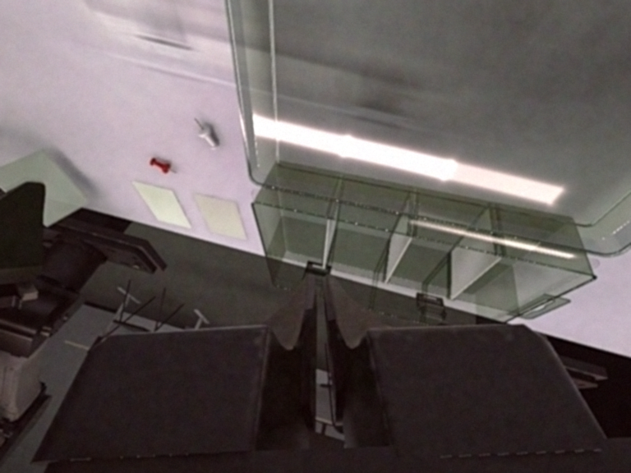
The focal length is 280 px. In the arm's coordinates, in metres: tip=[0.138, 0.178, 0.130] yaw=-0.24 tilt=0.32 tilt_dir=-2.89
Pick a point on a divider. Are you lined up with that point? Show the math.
Divider: pixel (62, 196)
Spot straight below the gripper: (332, 219)
Error right in the picture ≈ -0.259 m
Error up in the picture ≈ -0.062 m (as if seen from straight overhead; perspective puts the point's pixel above the landing spot)
Picture right, in the arm's axes = (cos(yaw), sin(yaw)) = (cos(-0.24), sin(-0.24)) = (0.971, -0.238)
Picture up, in the arm's axes = (-sin(yaw), cos(yaw)) = (0.238, 0.971)
Move = error right * picture right + error up * picture up = -0.259 * (0.971, -0.238) + (-0.062) * (0.238, 0.971) = (-0.266, 0.001) m
New position = tip + move = (0.138, 0.178) + (-0.266, 0.001) = (-0.128, 0.179) m
Length of the move = sqrt((-0.266)^2 + 0.001^2) = 0.266 m
Lined up (within 0.02 m)? 0.266 >= 0.02, so no
